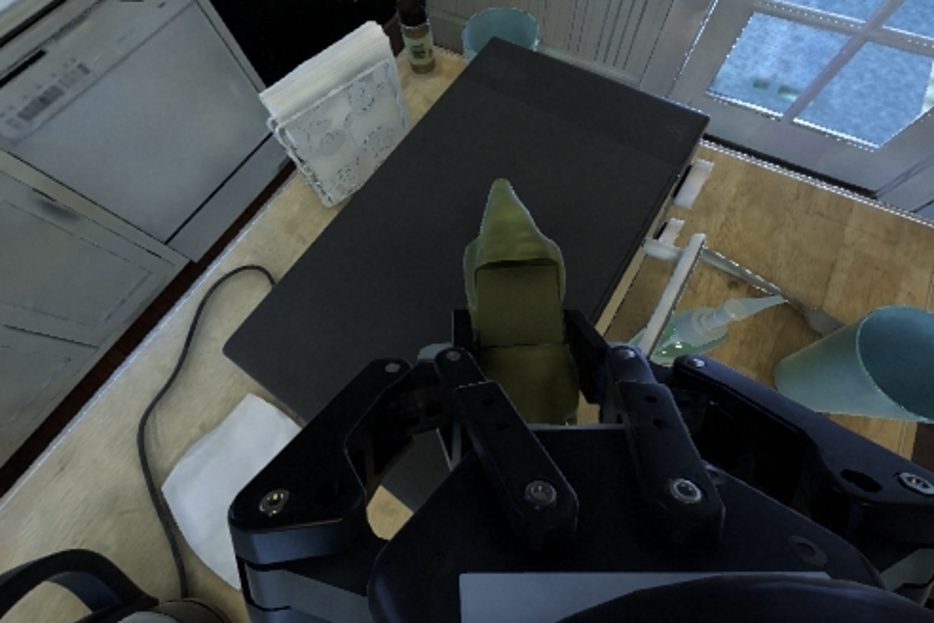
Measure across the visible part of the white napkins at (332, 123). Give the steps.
Physical span ~ 15.8 cm
Endpoints: (288, 154), (400, 79)
Apparent span = sqrt((400 - 288)**2 + (154 - 79)**2) = 135 px
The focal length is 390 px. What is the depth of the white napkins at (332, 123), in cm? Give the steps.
Depth = focal length * physical span / apparent span = 390 * 15.8 / 135 = 45.6 cm
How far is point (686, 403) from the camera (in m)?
0.118
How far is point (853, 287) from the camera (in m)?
0.449
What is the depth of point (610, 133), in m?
0.311
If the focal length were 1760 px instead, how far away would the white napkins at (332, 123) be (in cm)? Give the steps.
Depth = focal length * physical span / apparent span = 1760 * 15.8 / 135 = 206.0 cm
